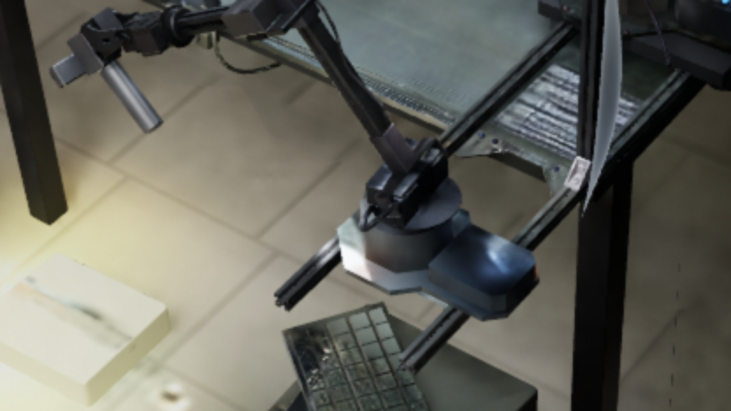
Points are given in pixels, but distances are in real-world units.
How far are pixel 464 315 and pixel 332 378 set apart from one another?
30.8cm

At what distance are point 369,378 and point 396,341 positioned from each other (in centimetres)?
6.5

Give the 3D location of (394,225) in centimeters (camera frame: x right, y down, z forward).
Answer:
(3.2, 2.2, 209.5)

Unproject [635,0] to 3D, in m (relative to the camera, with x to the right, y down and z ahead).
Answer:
(0.340, -0.258, 2.427)

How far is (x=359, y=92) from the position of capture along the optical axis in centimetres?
204.1

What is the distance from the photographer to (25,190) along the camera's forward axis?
10.988 ft

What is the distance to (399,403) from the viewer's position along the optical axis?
234.4 cm

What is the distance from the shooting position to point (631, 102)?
2.38m

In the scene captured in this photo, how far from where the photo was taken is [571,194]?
7.345 feet

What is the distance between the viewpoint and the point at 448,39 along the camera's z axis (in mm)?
2486

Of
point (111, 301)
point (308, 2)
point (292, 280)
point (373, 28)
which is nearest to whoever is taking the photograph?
point (308, 2)

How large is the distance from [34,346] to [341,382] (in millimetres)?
870

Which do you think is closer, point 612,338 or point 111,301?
point 612,338

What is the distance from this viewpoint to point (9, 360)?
10.234ft

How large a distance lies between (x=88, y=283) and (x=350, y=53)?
2.932 feet

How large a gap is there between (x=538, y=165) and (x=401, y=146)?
0.29 m

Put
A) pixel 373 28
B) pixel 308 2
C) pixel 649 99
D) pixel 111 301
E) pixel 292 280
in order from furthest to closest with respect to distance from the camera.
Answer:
pixel 111 301 → pixel 373 28 → pixel 649 99 → pixel 292 280 → pixel 308 2

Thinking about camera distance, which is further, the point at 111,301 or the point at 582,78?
the point at 111,301

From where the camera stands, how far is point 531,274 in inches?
83.23

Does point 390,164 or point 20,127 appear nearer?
point 390,164

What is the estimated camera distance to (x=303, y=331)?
244.7cm

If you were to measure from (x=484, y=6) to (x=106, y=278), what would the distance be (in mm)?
960

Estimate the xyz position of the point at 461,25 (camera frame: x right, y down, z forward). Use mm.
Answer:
(125, -235, 2507)
